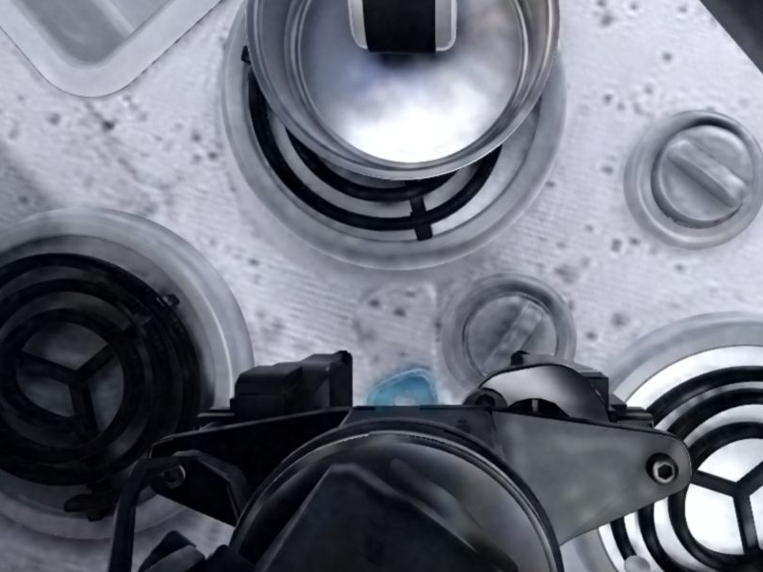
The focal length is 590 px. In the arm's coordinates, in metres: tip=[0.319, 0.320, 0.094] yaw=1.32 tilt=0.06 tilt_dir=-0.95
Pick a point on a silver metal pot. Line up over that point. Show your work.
Silver metal pot: at (312, 66)
Going straight down, the gripper lands at: (442, 352)
Error right in the picture ≈ -0.045 m
Error up in the picture ≈ 0.107 m
Picture right, in the arm's axes = (cos(yaw), sin(yaw)) = (cos(1.32), sin(1.32)) = (0.248, 0.969)
Picture up, in the arm's axes = (-sin(yaw), cos(yaw)) = (-0.969, 0.248)
Move = error right × picture right + error up × picture up = -0.045 × (0.248, 0.969) + 0.107 × (-0.969, 0.248) = (-0.115, -0.017) m
New position = tip + move = (0.319, 0.320) + (-0.115, -0.017) = (0.204, 0.303) m
Distance to move = √((-0.115)² + (-0.017)²) = 0.116 m
Lined up already (within 0.02 m)? 0.116 ≥ 0.02, so no
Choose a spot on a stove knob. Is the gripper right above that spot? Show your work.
Stove knob: at (711, 177)
Going straight down, the gripper lands at: (442, 352)
Error right in the picture ≈ 0.095 m
Error up in the picture ≈ 0.067 m
Picture right, in the arm's axes = (cos(yaw), sin(yaw)) = (cos(1.32), sin(1.32)) = (0.248, 0.969)
Picture up, in the arm's axes = (-sin(yaw), cos(yaw)) = (-0.969, 0.248)
Move = error right × picture right + error up × picture up = 0.095 × (0.248, 0.969) + 0.067 × (-0.969, 0.248) = (-0.041, 0.109) m
New position = tip + move = (0.319, 0.320) + (-0.041, 0.109) = (0.278, 0.429) m
Distance to move = √((-0.041)² + 0.109²) = 0.116 m
Lined up (within 0.02 m)? 0.116 ≥ 0.02, so no
